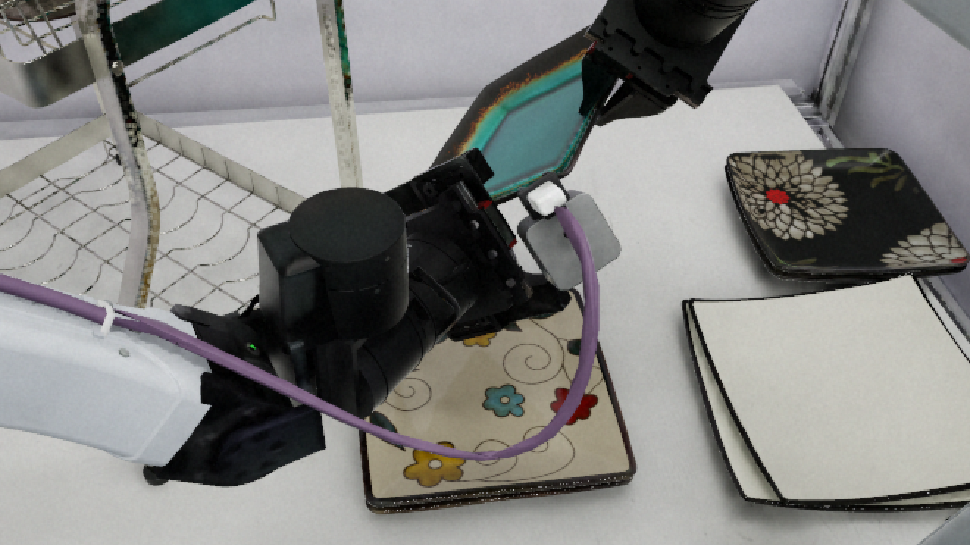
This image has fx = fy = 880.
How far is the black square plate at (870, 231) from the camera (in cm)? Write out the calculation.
True span ≈ 19.9 cm
Edges: (743, 215), (937, 208)
Span in the image = √((937 - 743)² + (215 - 208)²) = 194 px
Distance = focal length × true span / span in the image = 880 × 19.9 / 194 = 90.3 cm
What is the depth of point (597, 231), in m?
0.470
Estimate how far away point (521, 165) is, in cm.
62.8
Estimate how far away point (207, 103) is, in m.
1.131
